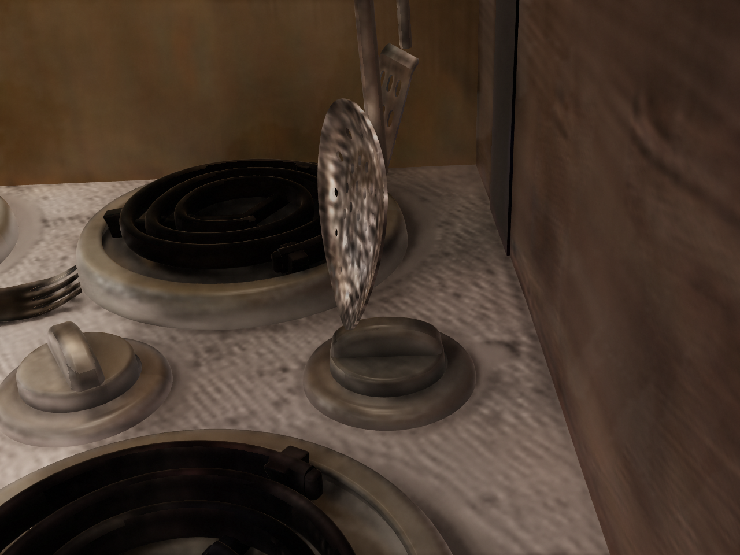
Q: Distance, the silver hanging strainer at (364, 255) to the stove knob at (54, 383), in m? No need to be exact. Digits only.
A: 0.13
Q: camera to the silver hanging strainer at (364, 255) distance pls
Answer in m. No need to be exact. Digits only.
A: 0.17
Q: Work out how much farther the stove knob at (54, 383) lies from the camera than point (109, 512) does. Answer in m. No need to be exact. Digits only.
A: 0.05
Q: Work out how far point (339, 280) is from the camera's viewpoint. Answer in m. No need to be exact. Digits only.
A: 0.19
